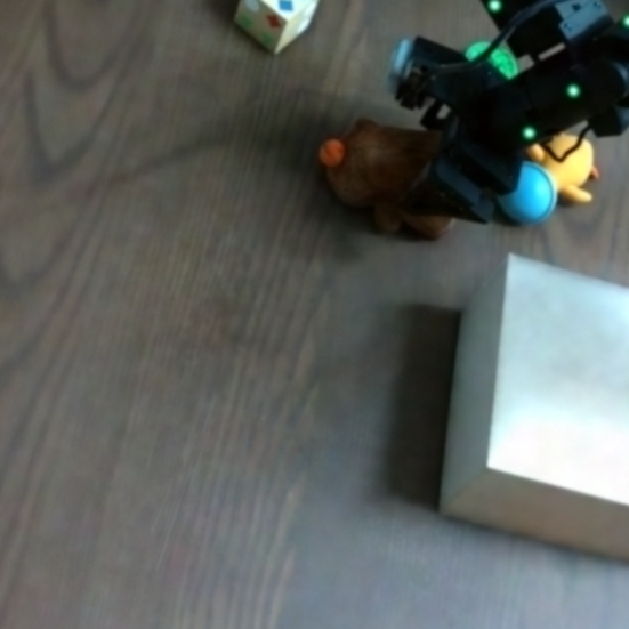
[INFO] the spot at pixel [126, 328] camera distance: 109.4 centimeters.
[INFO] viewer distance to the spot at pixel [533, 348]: 106.1 centimeters.
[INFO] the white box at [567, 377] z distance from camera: 105.8 centimeters.
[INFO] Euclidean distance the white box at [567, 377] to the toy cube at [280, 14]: 41.0 centimeters.
